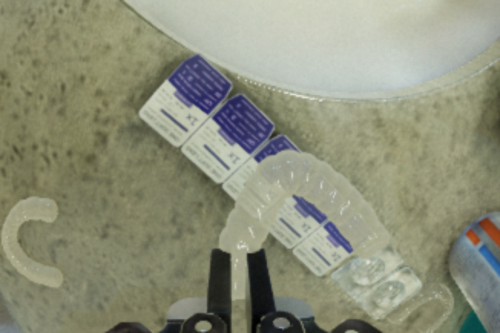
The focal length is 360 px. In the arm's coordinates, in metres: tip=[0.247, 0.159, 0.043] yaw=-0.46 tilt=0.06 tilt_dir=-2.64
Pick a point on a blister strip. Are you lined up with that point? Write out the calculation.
Blister strip: at (207, 89)
Where the gripper would land: (238, 191)
Gap right in the picture ≈ -0.016 m
Gap up in the picture ≈ 0.055 m
Picture right, in the arm's axes = (cos(yaw), sin(yaw)) = (cos(-0.46), sin(-0.46)) = (0.896, -0.444)
Picture up, in the arm's axes = (-sin(yaw), cos(yaw)) = (0.444, 0.896)
Move = gap right × picture right + gap up × picture up = -0.016 × (0.896, -0.444) + 0.055 × (0.444, 0.896) = (0.010, 0.056) m
New position = tip + move = (0.247, 0.159) + (0.010, 0.056) = (0.257, 0.215) m
Distance to move = √(0.010² + 0.056²) = 0.057 m
Lined up (within 0.02 m)? 0.057 ≥ 0.02, so no
